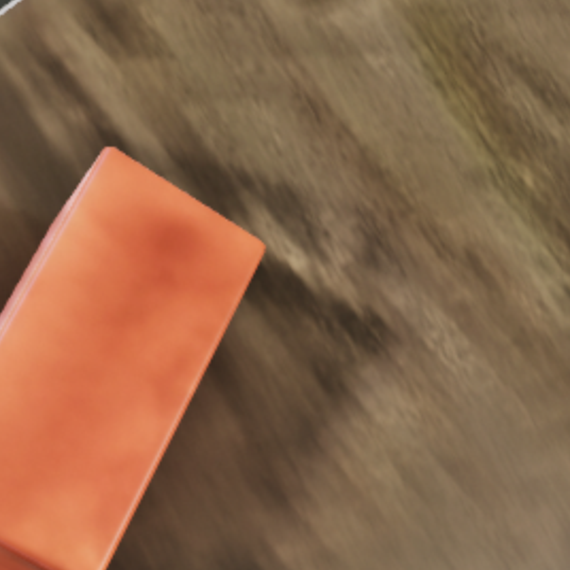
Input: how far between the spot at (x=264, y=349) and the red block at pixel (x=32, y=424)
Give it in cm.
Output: 6.3
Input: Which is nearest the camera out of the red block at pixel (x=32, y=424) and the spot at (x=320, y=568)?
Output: red block at pixel (x=32, y=424)
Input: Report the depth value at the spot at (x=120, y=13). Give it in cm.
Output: 24.9
